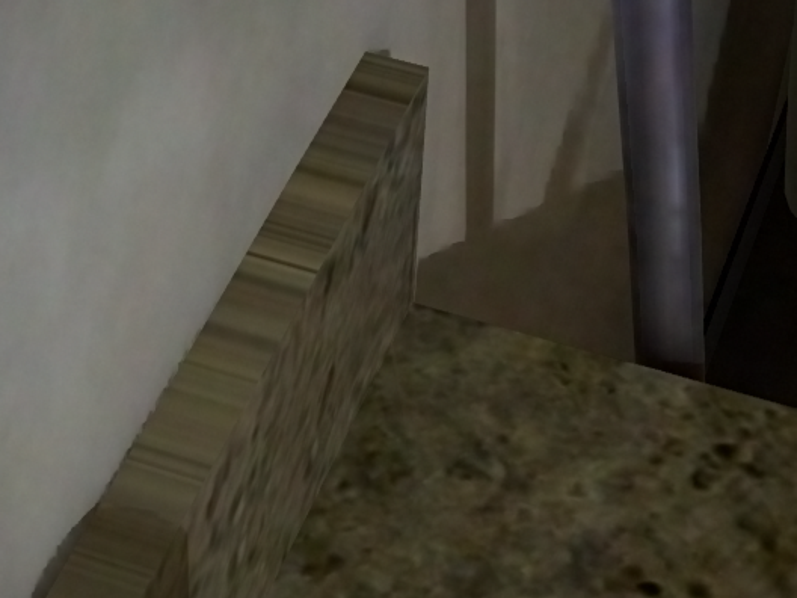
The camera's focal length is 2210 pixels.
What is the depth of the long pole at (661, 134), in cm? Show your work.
True size ≈ 1.8 cm
Opposite edges: (620, 136), (697, 133)
Size in pixels = √((697 − 620)² + (136 − 133)²) = 77 px
Distance = focal length × true size ÷ size in pixels = 2210 × 1.8 ÷ 77 = 51.7 cm
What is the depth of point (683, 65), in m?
0.501
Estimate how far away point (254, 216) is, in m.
0.464
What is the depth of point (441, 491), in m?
0.521
